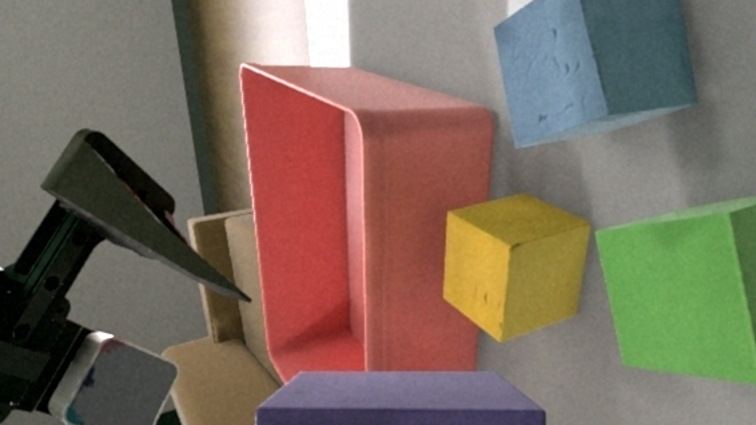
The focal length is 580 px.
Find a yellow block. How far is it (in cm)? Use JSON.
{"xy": [532, 251], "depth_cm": 31.1}
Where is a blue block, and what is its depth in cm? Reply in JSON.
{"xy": [556, 83], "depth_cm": 25.1}
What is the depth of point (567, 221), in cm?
33.0
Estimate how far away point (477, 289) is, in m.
0.335
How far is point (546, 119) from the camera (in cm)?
26.0
